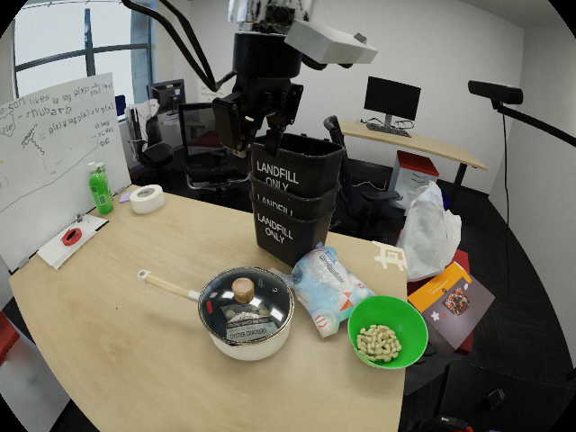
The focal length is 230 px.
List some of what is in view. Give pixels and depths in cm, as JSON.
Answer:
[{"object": "glass pot lid", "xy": [259, 314], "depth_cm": 34.7}, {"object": "green bowl", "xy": [409, 328], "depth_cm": 38.3}, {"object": "peanuts", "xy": [367, 338], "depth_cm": 38.6}, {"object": "white pot", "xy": [255, 352], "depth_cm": 33.8}]

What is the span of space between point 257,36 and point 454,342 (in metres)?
0.806

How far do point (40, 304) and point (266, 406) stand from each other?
0.660 m

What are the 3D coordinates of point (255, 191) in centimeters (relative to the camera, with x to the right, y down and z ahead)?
(-7.4, -5.5, 51.7)

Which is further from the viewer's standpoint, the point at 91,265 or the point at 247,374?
the point at 91,265

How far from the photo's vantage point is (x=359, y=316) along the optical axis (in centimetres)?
41.1

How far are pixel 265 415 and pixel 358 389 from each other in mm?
167

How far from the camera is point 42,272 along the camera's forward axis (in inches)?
17.15

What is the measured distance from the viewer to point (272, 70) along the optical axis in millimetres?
192

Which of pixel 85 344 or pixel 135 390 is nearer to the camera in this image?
pixel 135 390

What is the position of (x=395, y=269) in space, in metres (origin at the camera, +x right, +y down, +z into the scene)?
(0.289, 0.144, 0.570)

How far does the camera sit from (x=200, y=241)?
2.089 feet

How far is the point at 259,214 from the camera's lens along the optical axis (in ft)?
1.777

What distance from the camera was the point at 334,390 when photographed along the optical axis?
0.319 meters

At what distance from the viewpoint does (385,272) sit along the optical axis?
1.845ft

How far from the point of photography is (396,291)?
508 millimetres

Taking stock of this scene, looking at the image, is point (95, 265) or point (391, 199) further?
point (391, 199)

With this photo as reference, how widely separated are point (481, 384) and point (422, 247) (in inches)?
19.68
